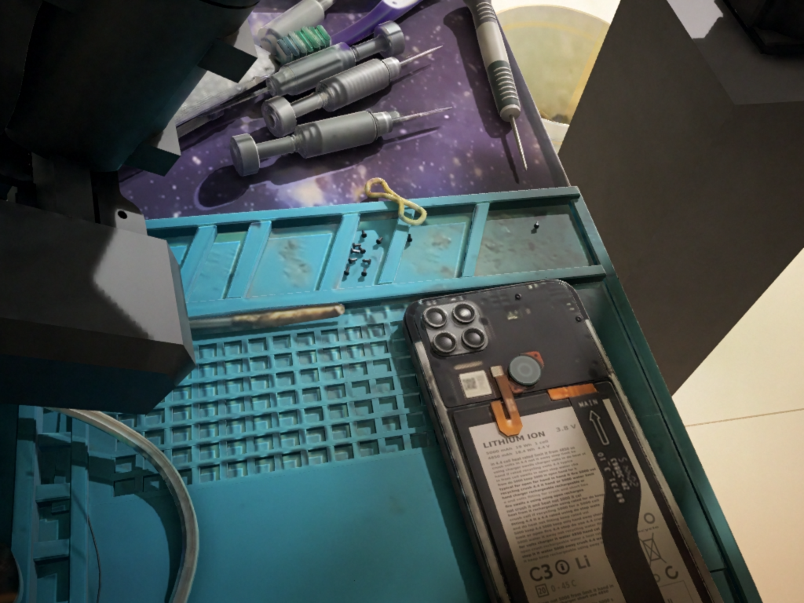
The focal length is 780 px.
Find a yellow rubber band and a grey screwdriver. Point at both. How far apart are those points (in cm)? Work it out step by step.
Yellow rubber band: at (389, 194), depth: about 33.8 cm
Grey screwdriver: at (309, 71), depth: about 37.2 cm
Offset across the image: about 7.4 cm
Depth offset = 37.2 - 33.8 = 3.4 cm
Straight-line distance = sqrt(offset across the image^2 + depth offset^2) = sqrt(7.4^2 + 3.4^2) = 8.1 cm
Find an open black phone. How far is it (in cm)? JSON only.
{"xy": [523, 420], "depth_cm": 28.1}
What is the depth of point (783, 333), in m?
1.297
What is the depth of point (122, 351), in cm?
18.7
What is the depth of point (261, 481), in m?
0.265
